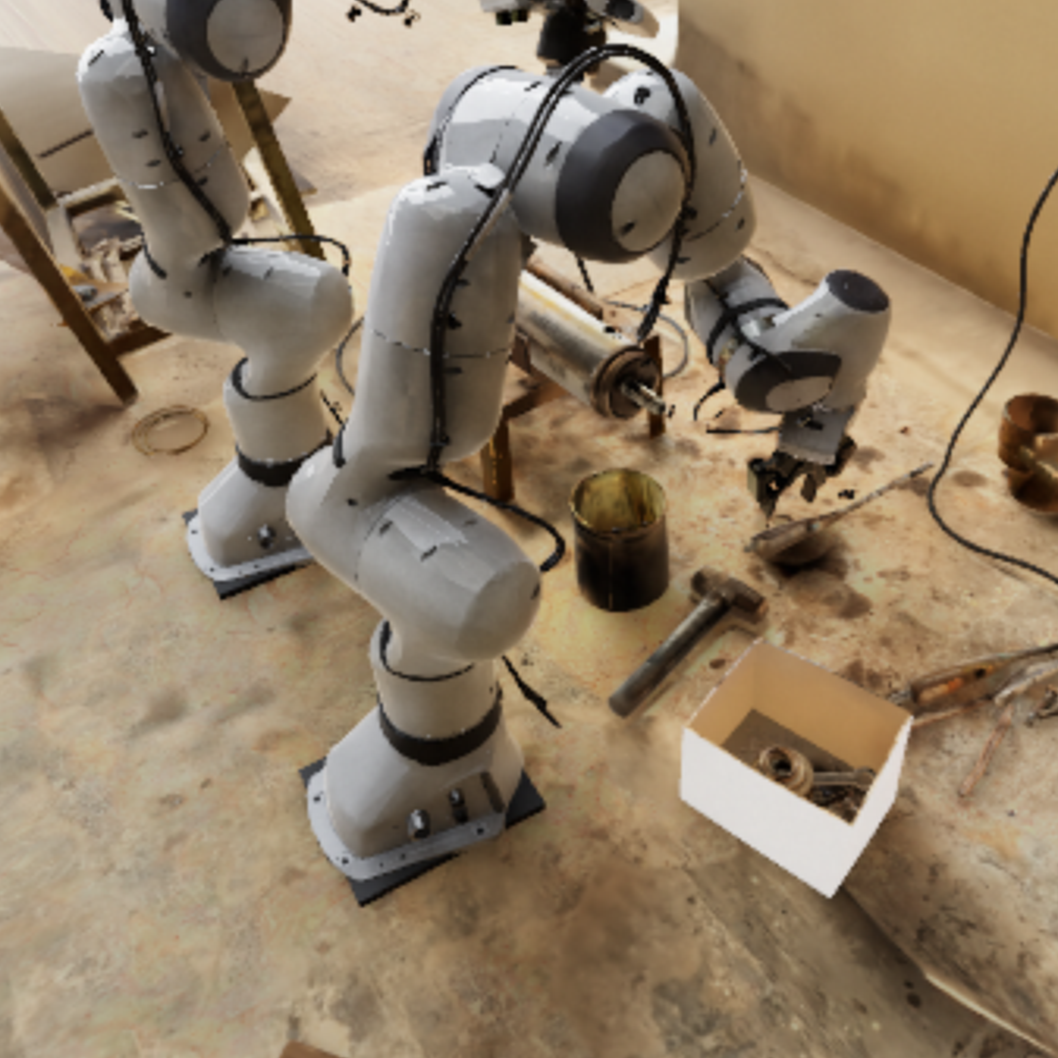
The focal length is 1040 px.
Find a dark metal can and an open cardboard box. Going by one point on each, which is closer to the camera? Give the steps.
Dark metal can: pixel (594, 500), depth ~ 125.5 cm
Open cardboard box: pixel (742, 723), depth ~ 110.5 cm
Depths: 110.5 < 125.5
Answer: open cardboard box
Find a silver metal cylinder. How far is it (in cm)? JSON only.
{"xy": [604, 359], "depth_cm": 119.4}
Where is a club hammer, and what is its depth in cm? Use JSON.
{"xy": [717, 607], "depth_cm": 120.5}
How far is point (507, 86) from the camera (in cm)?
73.6
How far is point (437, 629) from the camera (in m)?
0.782
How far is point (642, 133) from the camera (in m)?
0.678
